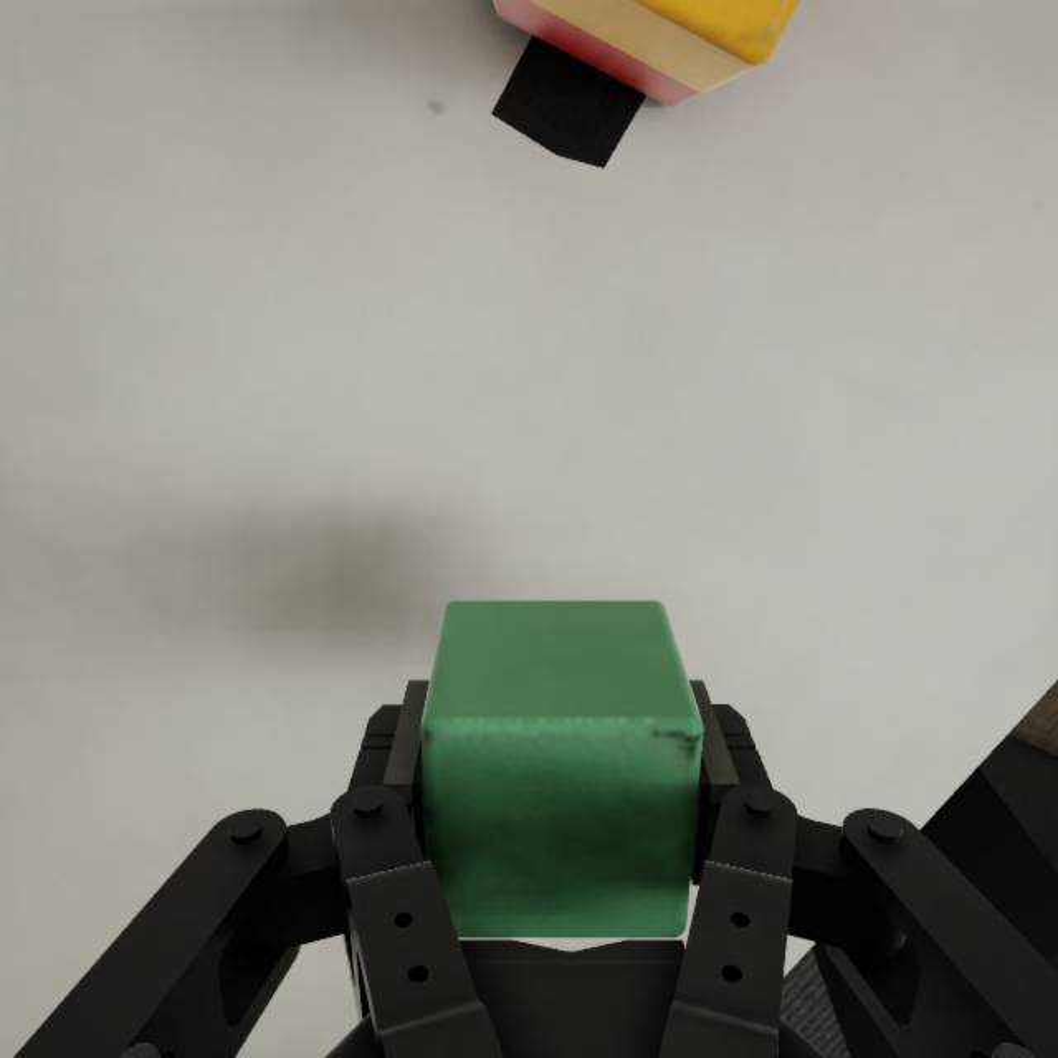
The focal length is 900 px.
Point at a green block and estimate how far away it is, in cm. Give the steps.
Pixel: (541, 698)
Edge pixels: (562, 600), (562, 937)
Span in pixels = 937 - 600 = 337 px
Physical span: about 6.3 cm
Depth = focal length * physical span / span in pixels = 900 * 6.3 / 337 = 16.8 cm
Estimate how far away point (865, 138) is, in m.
0.211
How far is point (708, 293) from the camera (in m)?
0.224
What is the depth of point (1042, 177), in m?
0.214
